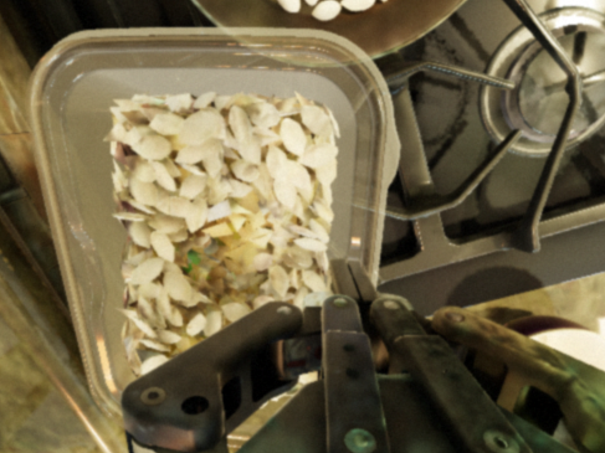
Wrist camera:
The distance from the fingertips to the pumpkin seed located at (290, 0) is 18.4 cm.
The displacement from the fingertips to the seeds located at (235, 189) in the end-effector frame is 4.9 cm left, 3.3 cm up and 3.2 cm forward.
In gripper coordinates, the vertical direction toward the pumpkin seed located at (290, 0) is up.
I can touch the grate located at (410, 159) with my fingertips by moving 7.5 cm right, 2.8 cm up and 16.1 cm forward.
